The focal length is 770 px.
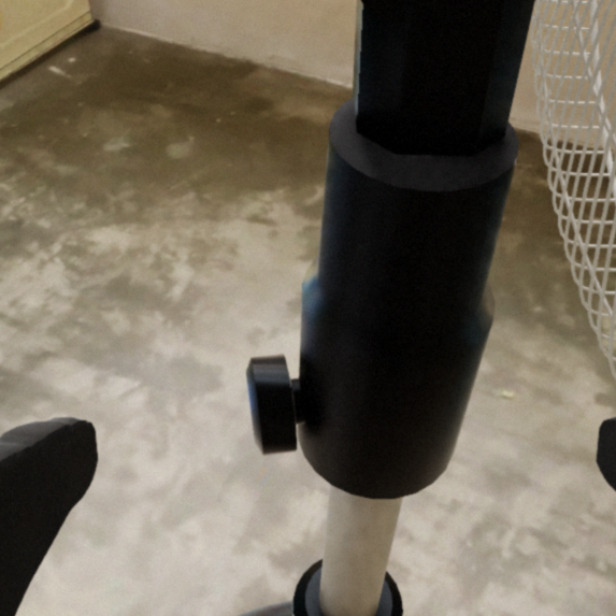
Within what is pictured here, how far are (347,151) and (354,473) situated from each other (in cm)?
10.3

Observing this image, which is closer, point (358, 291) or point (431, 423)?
point (358, 291)

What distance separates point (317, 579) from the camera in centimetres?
35.4

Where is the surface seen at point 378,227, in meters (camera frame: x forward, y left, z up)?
(0.165, -0.015, 0.017)

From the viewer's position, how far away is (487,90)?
0.153m

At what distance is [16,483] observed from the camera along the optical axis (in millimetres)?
97

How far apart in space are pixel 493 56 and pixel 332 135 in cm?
3.8

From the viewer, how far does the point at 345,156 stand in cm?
16.3

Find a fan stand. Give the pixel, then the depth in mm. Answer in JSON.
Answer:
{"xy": [435, 125], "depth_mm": 159}

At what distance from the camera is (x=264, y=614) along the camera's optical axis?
2.736ft

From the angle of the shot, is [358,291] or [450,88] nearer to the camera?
[450,88]

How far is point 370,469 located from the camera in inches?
8.74

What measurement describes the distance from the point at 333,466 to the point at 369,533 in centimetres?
5.9

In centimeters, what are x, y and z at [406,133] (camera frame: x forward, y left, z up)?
(16.0, -2.1, 3.6)

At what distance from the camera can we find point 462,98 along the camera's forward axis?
154 millimetres

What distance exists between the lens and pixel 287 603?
2.770 feet

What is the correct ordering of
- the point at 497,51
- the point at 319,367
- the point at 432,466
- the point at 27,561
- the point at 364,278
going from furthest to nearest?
1. the point at 432,466
2. the point at 319,367
3. the point at 364,278
4. the point at 497,51
5. the point at 27,561
